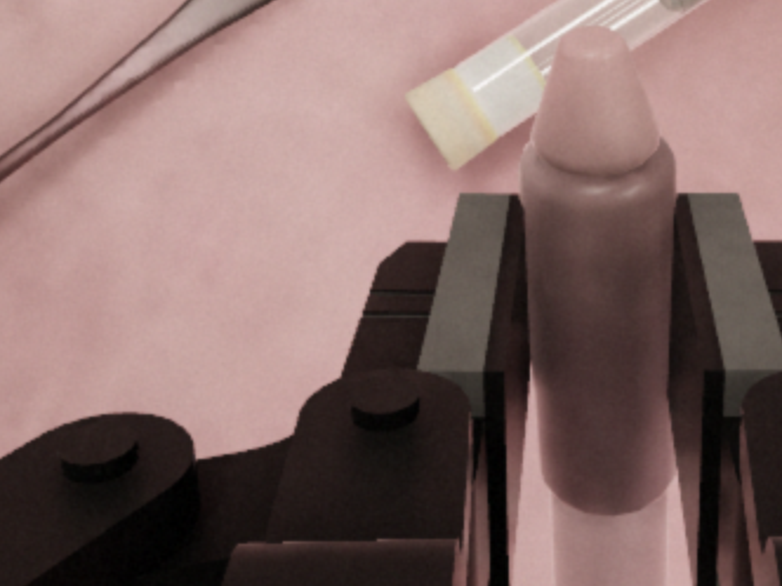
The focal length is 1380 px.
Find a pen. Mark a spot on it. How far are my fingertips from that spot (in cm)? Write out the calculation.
Where the fingertips would meet: pixel (599, 311), depth ~ 13.5 cm
Pen: pixel (578, 184), depth ~ 12.6 cm
Ahead = object depth - fingertip depth = 12.6 - 13.5 = -0.9 cm
Right of the fingertips ~ -0.2 cm
Down from the fingertips ~ -1.3 cm
Straight-line distance = sqrt(ahead**2 + right**2 + down**2) = sqrt((-0.9)**2 + (-0.2)**2 + (-1.3)**2) = 1.6 cm
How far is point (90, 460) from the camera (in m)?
0.088
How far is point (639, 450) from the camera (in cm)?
14.1
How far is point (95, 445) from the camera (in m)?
0.090
